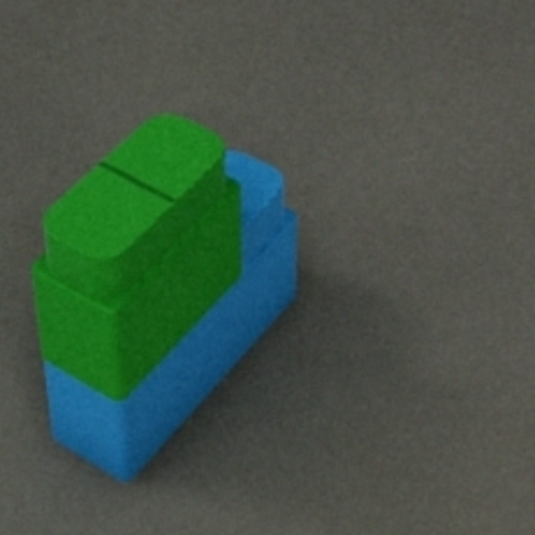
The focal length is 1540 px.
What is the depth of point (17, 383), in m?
0.489
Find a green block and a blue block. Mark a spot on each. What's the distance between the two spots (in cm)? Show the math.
Green block: pixel (93, 274), depth ≈ 40.7 cm
Blue block: pixel (258, 306), depth ≈ 49.1 cm
Difference across the image ≈ 5.0 cm
Depth difference = 49.1 - 40.7 = 8.4 cm
Straight-line distance = sqrt(difference across the image^2 + depth difference^2) = sqrt(5.0^2 + 8.4^2) = 9.8 cm
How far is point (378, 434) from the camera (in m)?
0.473
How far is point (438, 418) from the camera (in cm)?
47.7
